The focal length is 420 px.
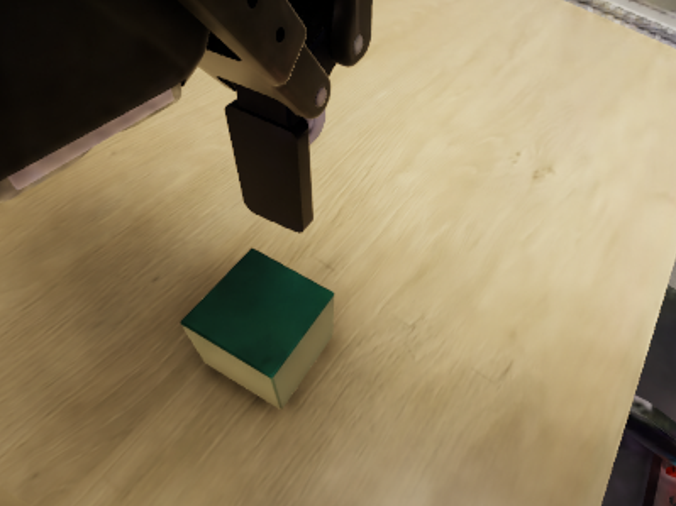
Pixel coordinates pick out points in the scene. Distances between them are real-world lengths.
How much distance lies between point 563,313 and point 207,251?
9.25 inches

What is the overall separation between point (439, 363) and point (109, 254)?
211 mm

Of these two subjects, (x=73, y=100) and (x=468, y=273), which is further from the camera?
(x=468, y=273)

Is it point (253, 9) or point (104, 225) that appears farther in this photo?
point (104, 225)

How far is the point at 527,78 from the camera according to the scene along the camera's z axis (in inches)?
16.32

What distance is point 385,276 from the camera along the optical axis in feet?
0.895

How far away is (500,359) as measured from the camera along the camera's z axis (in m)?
0.241

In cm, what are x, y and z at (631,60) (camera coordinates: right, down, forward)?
(34.4, -22.5, 45.0)

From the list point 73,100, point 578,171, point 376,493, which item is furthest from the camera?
point 578,171

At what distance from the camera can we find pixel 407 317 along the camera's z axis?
0.256 m

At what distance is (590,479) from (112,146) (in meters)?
0.376

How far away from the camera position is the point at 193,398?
228 mm

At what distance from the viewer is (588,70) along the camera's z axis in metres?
0.431

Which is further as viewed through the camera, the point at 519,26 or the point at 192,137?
the point at 519,26

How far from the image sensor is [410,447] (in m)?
0.213

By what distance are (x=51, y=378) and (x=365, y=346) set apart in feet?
0.526

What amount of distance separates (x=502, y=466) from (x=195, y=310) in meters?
0.172

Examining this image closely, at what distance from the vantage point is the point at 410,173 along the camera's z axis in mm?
328

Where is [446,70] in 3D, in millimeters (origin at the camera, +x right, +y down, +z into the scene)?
(112, -184, 414)

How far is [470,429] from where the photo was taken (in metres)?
0.218

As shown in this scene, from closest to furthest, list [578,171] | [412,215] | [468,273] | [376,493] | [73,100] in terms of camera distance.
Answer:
[73,100] < [376,493] < [468,273] < [412,215] < [578,171]

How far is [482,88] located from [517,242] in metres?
0.188

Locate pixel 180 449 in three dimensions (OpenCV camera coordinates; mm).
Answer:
(-74, 96, 214)
